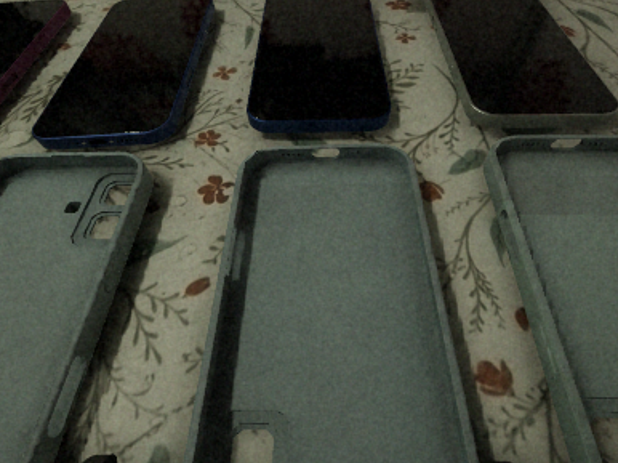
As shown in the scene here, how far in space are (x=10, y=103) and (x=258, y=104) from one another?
0.490ft

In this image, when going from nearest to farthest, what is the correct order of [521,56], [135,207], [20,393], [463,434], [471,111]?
[463,434] < [20,393] < [135,207] < [471,111] < [521,56]

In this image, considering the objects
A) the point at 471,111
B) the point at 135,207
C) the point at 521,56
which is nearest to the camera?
the point at 135,207

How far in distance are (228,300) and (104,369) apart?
0.146 ft

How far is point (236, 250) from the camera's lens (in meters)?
0.138

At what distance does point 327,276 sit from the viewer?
0.129 metres

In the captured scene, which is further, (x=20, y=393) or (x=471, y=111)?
(x=471, y=111)

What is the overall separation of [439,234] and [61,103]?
0.202m

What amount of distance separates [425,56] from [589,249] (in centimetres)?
14.4

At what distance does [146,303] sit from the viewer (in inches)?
5.16

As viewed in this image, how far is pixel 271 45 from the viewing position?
8.34 inches

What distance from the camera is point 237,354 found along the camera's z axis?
0.374 feet

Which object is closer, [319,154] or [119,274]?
[119,274]

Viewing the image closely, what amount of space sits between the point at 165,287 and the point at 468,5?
9.66 inches

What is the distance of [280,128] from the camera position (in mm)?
173

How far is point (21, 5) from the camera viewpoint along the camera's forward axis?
265 mm

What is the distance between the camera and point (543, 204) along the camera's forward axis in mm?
141

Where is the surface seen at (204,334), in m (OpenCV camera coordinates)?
(-0.035, 0.036, 0.122)

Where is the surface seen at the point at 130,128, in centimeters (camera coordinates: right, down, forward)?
(-8.5, -4.9, 17.7)

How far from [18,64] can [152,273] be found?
17.8cm

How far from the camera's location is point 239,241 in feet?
0.463

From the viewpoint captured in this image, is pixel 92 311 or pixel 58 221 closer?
pixel 92 311

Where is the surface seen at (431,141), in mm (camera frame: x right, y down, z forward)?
(60, -43, 170)
